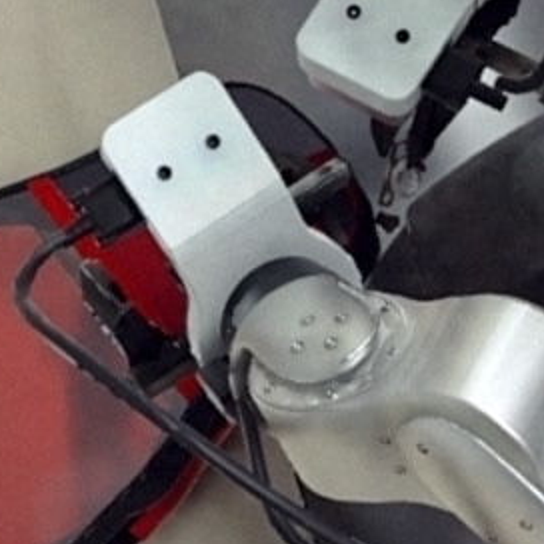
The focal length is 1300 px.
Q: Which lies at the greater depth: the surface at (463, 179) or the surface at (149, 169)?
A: the surface at (463, 179)
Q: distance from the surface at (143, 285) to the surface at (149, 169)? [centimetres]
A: 12.9 cm
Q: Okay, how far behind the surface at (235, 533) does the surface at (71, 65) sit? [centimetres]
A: 9.8 cm
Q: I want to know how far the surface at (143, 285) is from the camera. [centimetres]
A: 57.0 cm
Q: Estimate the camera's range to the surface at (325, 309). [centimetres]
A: 42.3 cm
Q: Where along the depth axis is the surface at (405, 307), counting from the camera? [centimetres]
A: 41.7 cm
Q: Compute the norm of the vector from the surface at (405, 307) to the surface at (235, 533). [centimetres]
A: 17.9 cm
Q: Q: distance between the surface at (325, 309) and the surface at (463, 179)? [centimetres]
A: 38.0 cm
